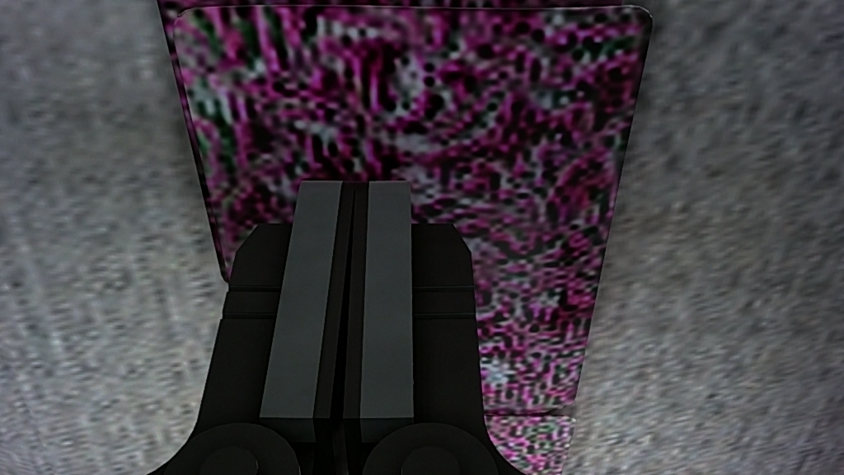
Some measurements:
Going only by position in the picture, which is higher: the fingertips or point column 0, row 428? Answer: The fingertips
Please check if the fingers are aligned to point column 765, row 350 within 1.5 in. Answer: No
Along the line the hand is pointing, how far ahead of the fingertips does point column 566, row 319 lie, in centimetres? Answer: 2
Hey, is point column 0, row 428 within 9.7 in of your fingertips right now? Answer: Yes
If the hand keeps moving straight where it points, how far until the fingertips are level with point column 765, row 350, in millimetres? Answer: 24
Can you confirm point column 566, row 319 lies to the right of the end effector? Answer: Yes
